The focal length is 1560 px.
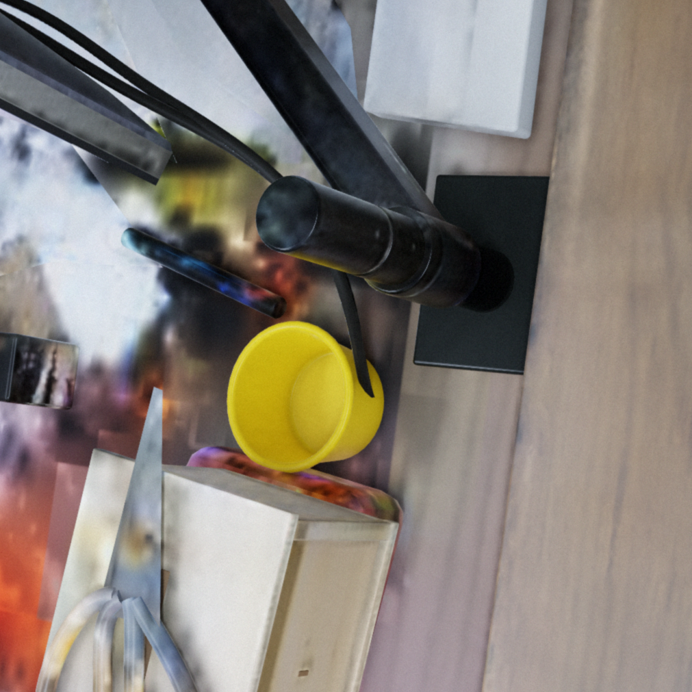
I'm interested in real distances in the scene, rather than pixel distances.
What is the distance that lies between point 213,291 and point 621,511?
0.347 metres

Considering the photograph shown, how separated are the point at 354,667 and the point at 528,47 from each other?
34.9cm

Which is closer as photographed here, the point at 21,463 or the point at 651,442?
the point at 651,442

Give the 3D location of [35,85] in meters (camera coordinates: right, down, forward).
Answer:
(-0.150, -0.126, 0.754)

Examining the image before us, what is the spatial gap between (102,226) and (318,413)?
0.729 feet

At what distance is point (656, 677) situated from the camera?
0.714 metres

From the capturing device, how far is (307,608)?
0.772m

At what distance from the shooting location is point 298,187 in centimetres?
70.4

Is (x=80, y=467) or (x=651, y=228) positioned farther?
(x=80, y=467)

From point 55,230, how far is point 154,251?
105 millimetres

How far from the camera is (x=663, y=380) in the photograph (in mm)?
730

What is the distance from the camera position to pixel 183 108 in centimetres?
84.6

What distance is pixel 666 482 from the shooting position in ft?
2.373

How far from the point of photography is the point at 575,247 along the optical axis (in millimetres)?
763

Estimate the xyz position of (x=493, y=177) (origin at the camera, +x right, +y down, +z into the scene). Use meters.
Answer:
(0.082, -0.094, 0.872)

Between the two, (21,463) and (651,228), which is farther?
(21,463)

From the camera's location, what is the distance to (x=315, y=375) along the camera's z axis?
0.929 meters
